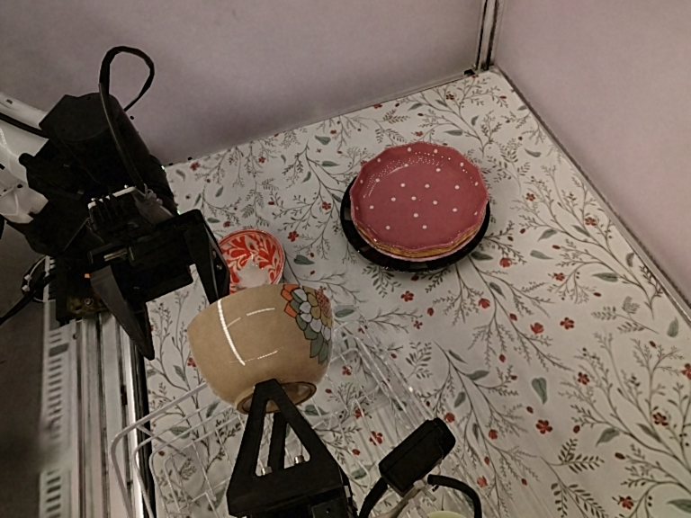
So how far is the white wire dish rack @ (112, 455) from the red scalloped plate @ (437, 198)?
21 inches

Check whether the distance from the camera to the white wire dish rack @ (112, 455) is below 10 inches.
No

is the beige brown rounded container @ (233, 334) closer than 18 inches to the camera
Yes

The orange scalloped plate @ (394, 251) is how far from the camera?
27 inches

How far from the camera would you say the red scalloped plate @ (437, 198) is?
28 inches

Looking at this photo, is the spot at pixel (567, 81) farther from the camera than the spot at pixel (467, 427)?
Yes

